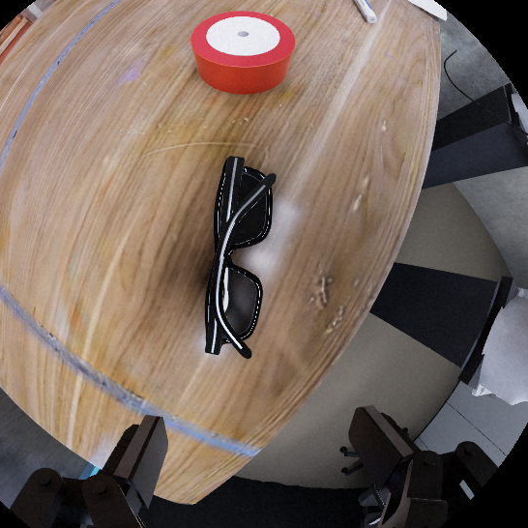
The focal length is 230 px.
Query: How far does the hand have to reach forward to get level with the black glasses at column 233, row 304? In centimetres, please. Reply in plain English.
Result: In the pointing direction, the distance still to close between the jaws and the black glasses at column 233, row 304 is 9.5cm.
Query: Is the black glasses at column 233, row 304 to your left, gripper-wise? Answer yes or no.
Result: Yes
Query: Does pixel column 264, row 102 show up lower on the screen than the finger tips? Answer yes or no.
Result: No.
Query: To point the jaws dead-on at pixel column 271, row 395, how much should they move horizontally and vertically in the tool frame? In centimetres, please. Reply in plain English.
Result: The sideways and vertical offset from the gripper's axis to pixel column 271, row 395 is 2.2cm right and 5.5cm down.
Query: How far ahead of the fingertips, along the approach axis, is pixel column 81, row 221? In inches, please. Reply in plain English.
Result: The approach depth from the fingertips to pixel column 81, row 221 is about 3.8in.
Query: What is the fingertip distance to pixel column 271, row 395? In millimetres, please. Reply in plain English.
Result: From the fingertips, the distance to pixel column 271, row 395 comes to 117mm.
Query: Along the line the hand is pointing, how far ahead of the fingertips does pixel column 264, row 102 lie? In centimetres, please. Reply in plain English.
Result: The gripper's remaining advance to be level with pixel column 264, row 102 is 8.8cm.
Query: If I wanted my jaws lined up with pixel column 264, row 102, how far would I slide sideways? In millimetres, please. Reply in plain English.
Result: The left/right gap between the gripper fingers and pixel column 264, row 102 measures 13mm right.
